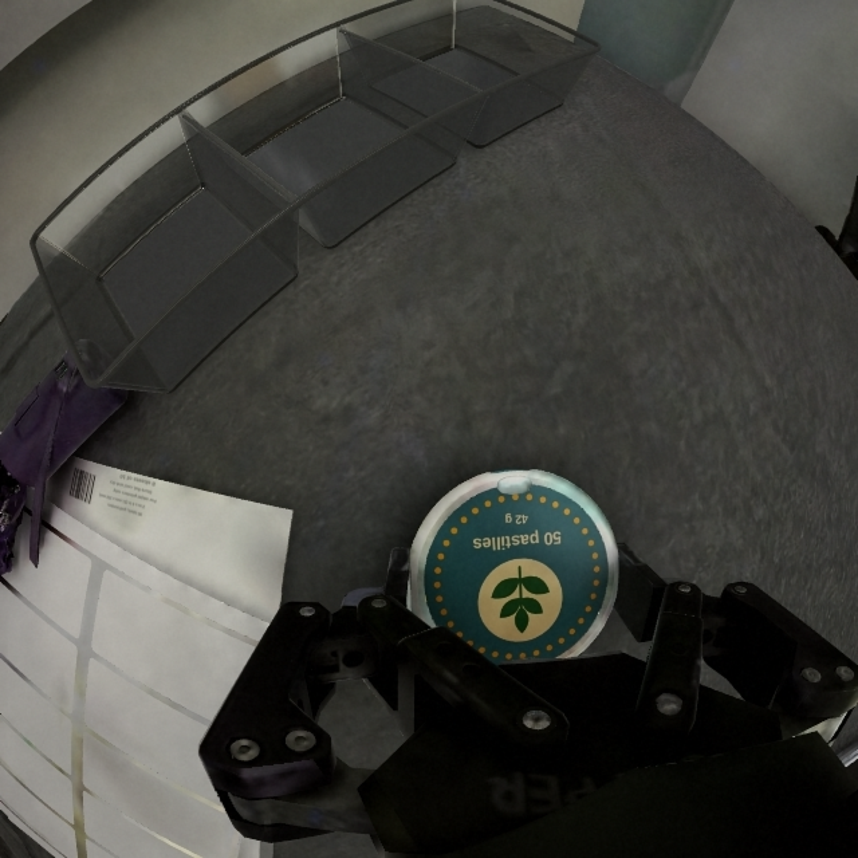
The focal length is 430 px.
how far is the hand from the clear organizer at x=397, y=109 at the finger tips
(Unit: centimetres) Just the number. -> 25.1
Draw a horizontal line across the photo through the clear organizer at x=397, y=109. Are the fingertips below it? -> yes
